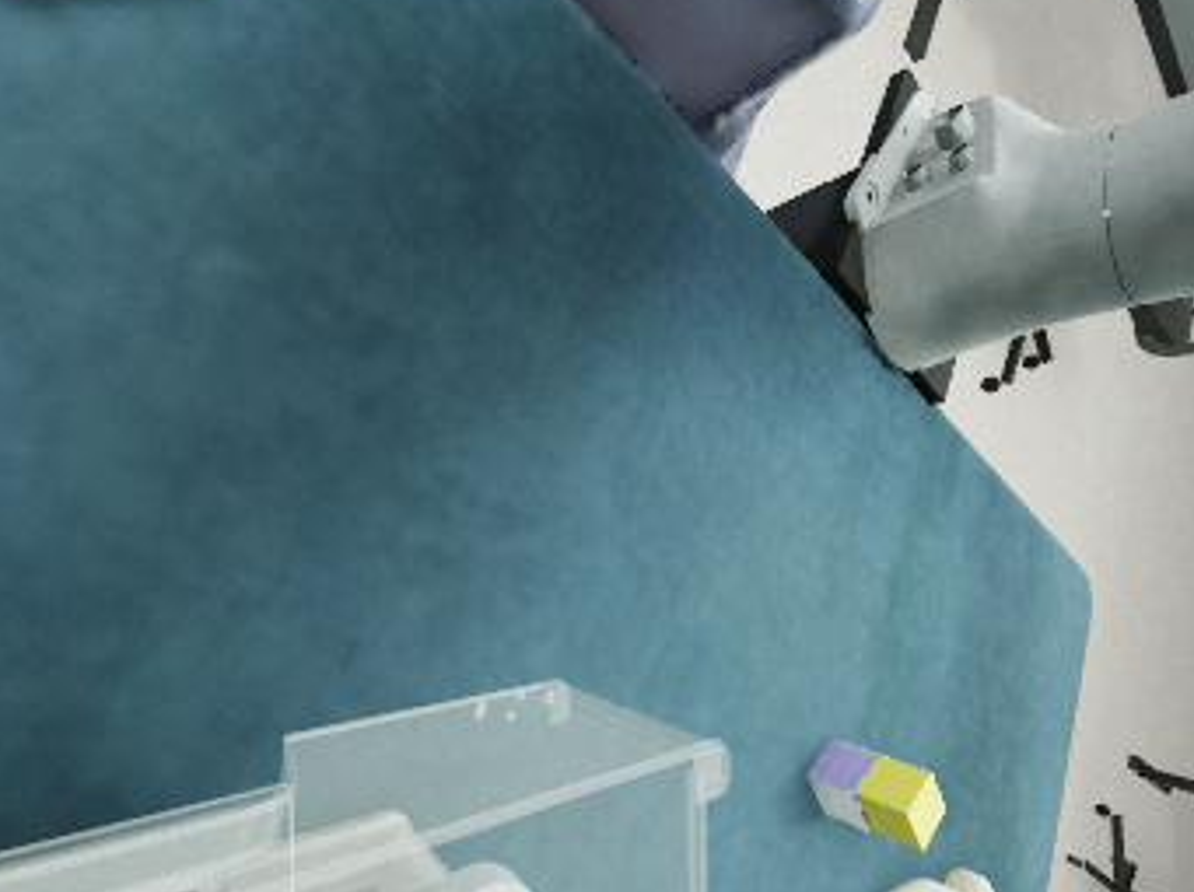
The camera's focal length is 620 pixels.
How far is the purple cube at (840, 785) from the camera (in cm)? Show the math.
Real size ≈ 5.1 cm
Endpoints: (838, 818), (845, 741)
Size in pixels = √((845 - 838)² + (818 - 741)²) = 77 px
Depth = focal length · real size / size in pixels = 620 · 5.1 / 77 = 41.1 cm
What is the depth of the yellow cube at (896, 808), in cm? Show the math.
Real size ≈ 5.0 cm
Endpoints: (883, 835), (917, 768)
Size in pixels = √((917 - 883)² + (835 - 768)²) = 75 px
Depth = focal length · real size / size in pixels = 620 · 5.0 / 75 = 41.3 cm
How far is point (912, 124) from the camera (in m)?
0.485
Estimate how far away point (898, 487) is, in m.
0.502
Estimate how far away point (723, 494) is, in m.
0.387
